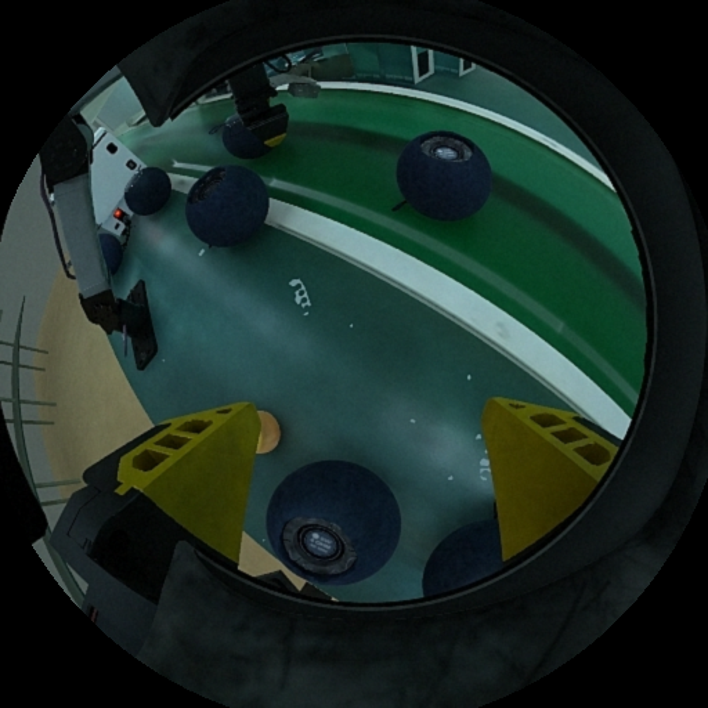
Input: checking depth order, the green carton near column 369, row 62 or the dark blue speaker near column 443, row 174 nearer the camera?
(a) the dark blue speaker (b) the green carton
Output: (a)
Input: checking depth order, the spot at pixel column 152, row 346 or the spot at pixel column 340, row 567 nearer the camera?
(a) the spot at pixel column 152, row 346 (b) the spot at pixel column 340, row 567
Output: (b)
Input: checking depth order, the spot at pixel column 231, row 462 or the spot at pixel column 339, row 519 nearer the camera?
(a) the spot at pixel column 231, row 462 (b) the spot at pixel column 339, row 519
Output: (a)
